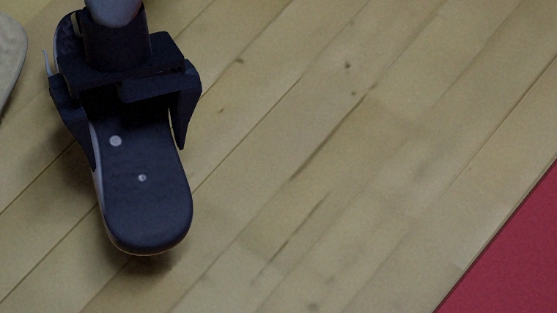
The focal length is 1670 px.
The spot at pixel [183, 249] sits 1.55 metres from the camera.
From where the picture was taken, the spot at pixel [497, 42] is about 1.70 metres away.
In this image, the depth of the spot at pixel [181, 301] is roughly 1.52 metres.
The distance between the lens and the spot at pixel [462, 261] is 1.56 metres.
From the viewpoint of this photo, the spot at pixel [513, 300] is 1.54 metres away.
